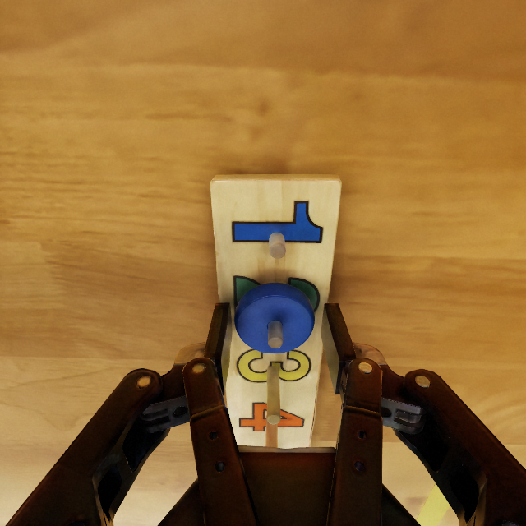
- the point at (89, 292) side relative to gripper (left/right): left
- the point at (407, 20) target offset from the fingertips: 4 cm right, then 12 cm up, then 1 cm forward
- tool tip to the point at (89, 292) along axis: 1 cm
- lateral correction for the point at (436, 16): 5 cm right
- Up or down in image to aim the gripper at the point at (436, 16): up
